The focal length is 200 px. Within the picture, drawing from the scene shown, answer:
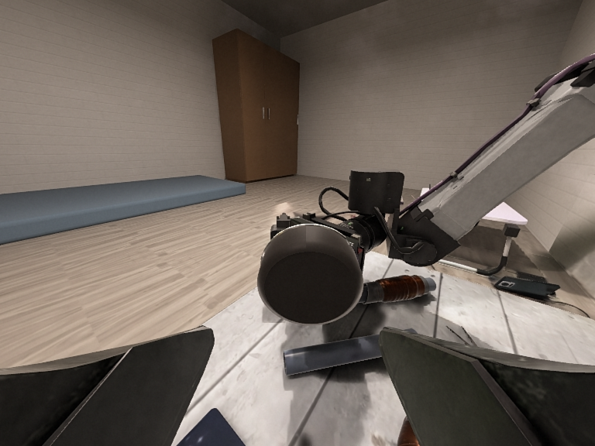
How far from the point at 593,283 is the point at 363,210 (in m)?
1.240

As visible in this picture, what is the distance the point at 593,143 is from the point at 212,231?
7.135 ft

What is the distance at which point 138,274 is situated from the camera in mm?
868

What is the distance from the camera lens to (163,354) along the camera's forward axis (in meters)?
0.067

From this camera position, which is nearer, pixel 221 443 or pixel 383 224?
pixel 221 443

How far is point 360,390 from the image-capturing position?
0.704 feet

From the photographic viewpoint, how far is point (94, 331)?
60.6cm

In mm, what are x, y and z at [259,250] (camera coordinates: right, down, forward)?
(-204, 149, 1093)

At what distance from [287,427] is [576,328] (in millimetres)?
439

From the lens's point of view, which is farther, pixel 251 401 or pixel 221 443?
pixel 251 401

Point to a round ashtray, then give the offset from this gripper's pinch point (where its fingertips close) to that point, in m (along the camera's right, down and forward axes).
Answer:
(289, 276), offset (-0.004, -0.013, 0.045)

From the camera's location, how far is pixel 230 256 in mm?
1025

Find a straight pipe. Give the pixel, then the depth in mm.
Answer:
[409,286], 330 mm

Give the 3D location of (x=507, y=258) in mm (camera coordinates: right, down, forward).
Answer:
(906, 152, 871)

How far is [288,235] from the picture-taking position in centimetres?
15.5

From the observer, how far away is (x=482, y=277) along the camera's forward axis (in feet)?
3.003

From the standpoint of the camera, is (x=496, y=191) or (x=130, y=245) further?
(x=130, y=245)

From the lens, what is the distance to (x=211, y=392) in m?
0.210

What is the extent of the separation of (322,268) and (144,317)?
778 millimetres
